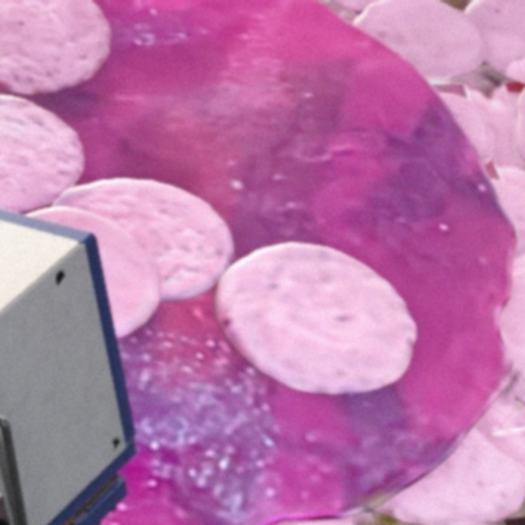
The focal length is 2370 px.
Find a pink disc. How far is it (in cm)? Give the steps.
Position in the image: (323, 323)
Edges: (223, 274), (408, 366)
Apparent size = √((408 − 223)² + (366 − 274)²) = 207 px
Real size ≈ 8.6 cm
Distance = focal length × real size ÷ apparent size = 2370 × 8.6 ÷ 207 = 98.5 cm
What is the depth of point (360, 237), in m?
1.026
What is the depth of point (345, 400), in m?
0.967
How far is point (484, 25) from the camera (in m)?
1.175
